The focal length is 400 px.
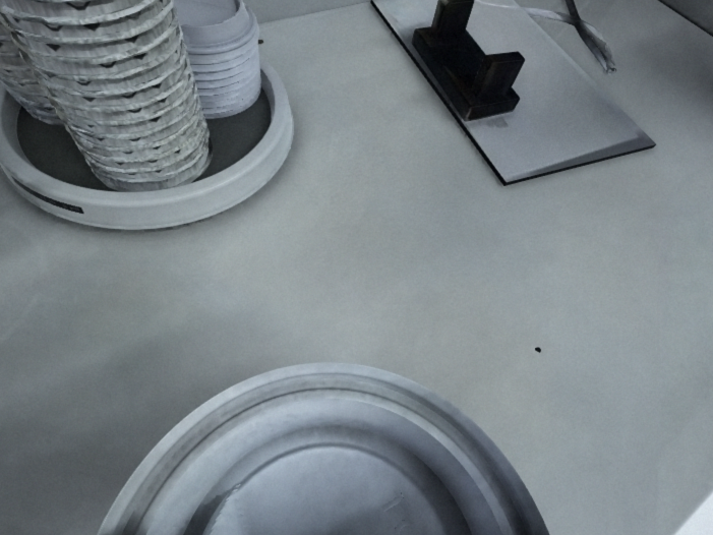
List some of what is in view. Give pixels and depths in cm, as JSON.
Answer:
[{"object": "white board", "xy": [489, 73], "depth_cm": 38.6}]

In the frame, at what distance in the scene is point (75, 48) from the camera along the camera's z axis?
21.3cm

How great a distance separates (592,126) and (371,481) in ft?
1.528

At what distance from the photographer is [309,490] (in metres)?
0.095

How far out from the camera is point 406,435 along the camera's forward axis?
0.327ft

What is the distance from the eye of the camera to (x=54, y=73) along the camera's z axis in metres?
0.221

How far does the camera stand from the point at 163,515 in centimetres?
8.4

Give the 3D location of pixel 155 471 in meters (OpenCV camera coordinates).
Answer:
(-0.045, 0.046, 0.087)

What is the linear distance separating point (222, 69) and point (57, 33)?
0.124m

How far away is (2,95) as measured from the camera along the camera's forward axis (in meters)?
0.312

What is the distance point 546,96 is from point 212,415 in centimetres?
48.9

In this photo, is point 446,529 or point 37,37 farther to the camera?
point 37,37

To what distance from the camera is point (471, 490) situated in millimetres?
88

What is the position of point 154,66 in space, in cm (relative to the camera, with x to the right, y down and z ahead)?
(-11.5, -11.3, 23.5)

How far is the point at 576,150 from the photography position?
41.4 centimetres

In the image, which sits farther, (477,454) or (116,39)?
(116,39)

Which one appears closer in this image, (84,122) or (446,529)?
(446,529)
